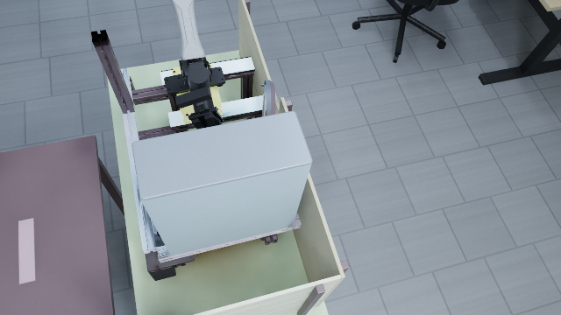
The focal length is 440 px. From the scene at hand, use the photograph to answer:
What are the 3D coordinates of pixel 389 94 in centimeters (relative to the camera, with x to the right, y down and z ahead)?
(69.0, -40.2, 277.5)

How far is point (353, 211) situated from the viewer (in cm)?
238.0

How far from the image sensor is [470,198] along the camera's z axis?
2.472 metres

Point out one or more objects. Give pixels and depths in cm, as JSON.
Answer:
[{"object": "laundry machine door", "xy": [269, 92], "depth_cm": 122.5}]

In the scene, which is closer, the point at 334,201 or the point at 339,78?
the point at 334,201

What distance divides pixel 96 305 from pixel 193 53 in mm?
833

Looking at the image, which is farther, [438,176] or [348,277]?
[438,176]

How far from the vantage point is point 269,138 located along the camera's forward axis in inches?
39.03

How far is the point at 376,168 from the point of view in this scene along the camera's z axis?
2516 mm

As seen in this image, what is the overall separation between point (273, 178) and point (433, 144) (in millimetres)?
1873

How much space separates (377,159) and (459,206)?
51.7cm

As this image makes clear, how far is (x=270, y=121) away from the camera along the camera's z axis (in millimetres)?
1014

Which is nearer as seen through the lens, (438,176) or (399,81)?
(438,176)

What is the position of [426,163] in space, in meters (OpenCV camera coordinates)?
(0.850, 0.033, 2.558)

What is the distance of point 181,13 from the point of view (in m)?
1.186

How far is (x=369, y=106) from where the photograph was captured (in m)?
2.718

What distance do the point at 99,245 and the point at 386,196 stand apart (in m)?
1.542

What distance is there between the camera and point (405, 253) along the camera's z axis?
2.291 m
